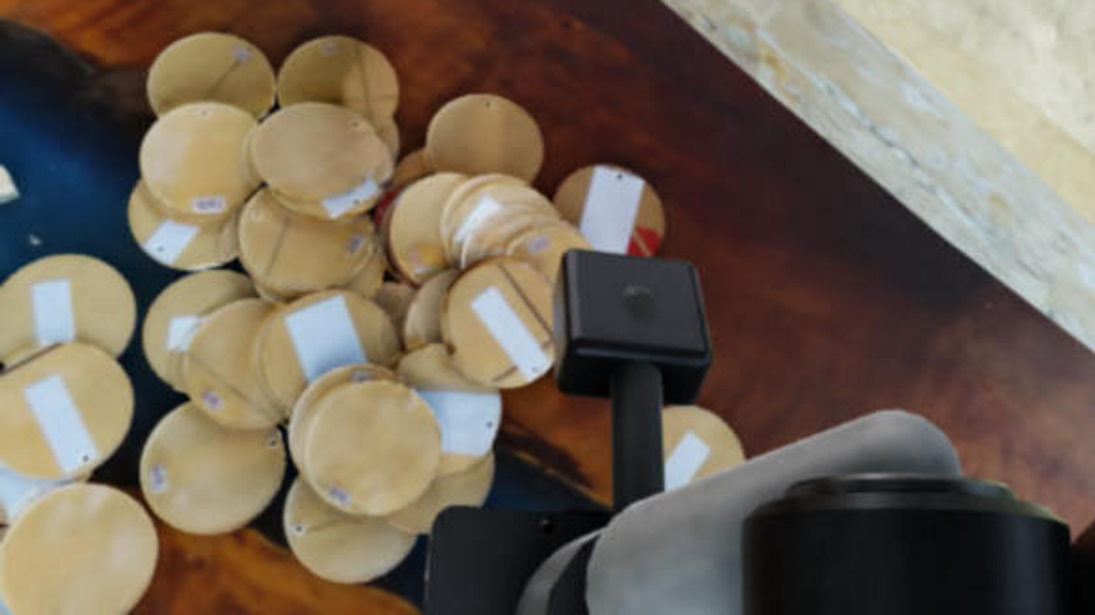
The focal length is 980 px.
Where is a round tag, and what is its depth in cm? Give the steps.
Location: (172, 340)
Edges: (153, 369), (228, 271)
Size in pixels = √((228 - 153)² + (369 - 271)²) = 123 px
Actual size ≈ 4.6 cm
Distance = focal length × actual size / size in pixels = 980 × 4.6 / 123 = 36.7 cm
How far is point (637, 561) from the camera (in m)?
0.20
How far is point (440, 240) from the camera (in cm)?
40.0
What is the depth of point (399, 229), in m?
0.40
